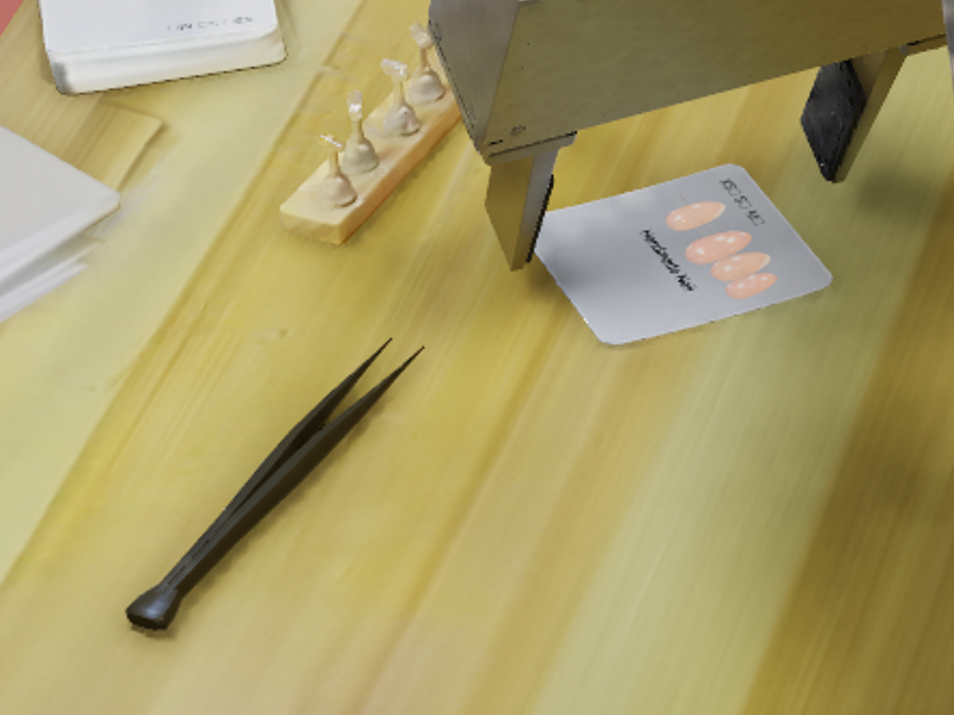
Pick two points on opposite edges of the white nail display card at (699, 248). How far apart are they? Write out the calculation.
Actual size ≈ 7.4 cm
Edge pixels: (558, 286), (790, 224)
Apparent size = √((790 − 558)² + (286 − 224)²) = 240 px
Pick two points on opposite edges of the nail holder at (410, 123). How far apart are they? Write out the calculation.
Actual size ≈ 2.6 cm
Edge pixels: (400, 60), (403, 139)
Apparent size = √((403 − 400)² + (139 − 60)²) = 79 px
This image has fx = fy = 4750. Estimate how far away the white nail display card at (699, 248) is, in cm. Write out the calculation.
Depth = focal length × actual size ÷ apparent size = 4750 × 7.4 ÷ 240 = 146.5 cm
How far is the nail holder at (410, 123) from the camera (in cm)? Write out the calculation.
Depth = focal length × actual size ÷ apparent size = 4750 × 2.6 ÷ 79 = 156.3 cm
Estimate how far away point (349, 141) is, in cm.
145.0
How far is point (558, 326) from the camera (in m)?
1.39
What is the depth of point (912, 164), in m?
1.45
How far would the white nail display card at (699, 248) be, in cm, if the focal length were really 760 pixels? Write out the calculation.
Depth = focal length × actual size ÷ apparent size = 760 × 7.4 ÷ 240 = 23.4 cm
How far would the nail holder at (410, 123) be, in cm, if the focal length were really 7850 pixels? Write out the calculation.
Depth = focal length × actual size ÷ apparent size = 7850 × 2.6 ÷ 79 = 258.4 cm
